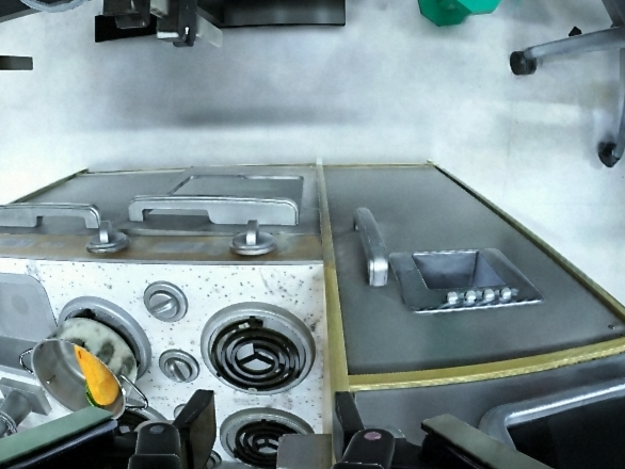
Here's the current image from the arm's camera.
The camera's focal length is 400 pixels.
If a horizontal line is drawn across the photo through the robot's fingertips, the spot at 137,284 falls above it.
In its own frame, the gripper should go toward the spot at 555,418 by 16.5 cm right and 4.7 cm down.
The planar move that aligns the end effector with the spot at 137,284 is 17.6 cm left and 1.3 cm up.
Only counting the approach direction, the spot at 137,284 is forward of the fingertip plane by 28.8 cm.
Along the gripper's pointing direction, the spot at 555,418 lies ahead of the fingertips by 5.0 cm.
